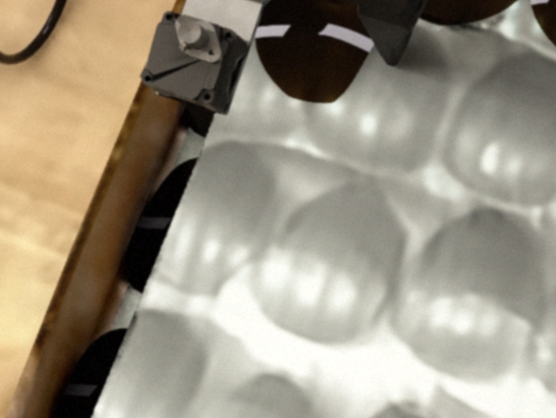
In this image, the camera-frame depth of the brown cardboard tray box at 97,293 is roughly 46.1 in.
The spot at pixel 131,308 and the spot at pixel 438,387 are 4.5 in apart.
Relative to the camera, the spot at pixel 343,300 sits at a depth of 45.8 in.
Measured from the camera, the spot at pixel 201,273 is 46.1 in away.
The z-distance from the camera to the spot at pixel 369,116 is 47.3 in.
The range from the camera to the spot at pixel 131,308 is 46.5 in.
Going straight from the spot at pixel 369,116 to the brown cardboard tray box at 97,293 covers 4.6 in.
